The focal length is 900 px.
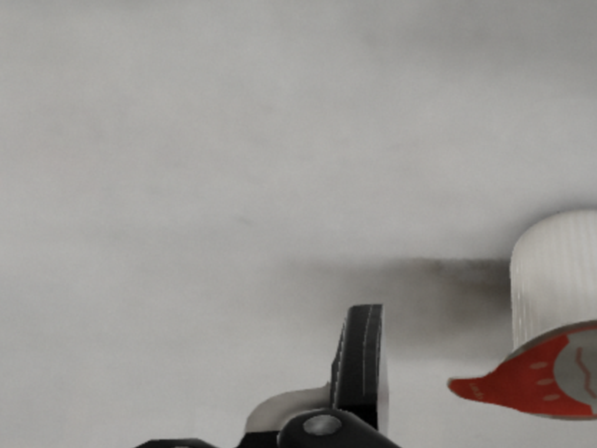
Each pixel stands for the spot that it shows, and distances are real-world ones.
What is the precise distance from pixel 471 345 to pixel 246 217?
6.3 cm

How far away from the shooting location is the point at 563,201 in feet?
0.541

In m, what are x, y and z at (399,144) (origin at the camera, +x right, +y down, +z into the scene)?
(0.018, -0.014, 0.158)

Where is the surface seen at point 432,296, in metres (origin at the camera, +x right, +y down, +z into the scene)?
(0.029, 0.015, 0.189)

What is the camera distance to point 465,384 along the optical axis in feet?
0.534

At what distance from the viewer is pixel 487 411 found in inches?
8.83

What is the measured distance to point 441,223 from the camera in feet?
0.564

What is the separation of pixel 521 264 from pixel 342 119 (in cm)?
4.4

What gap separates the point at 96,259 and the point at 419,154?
0.070 metres

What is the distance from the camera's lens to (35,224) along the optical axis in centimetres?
18.1

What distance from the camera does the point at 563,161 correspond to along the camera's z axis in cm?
15.7

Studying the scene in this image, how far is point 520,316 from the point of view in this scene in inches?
6.29

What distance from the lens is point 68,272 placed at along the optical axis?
0.191 meters

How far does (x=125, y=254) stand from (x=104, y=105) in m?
0.038
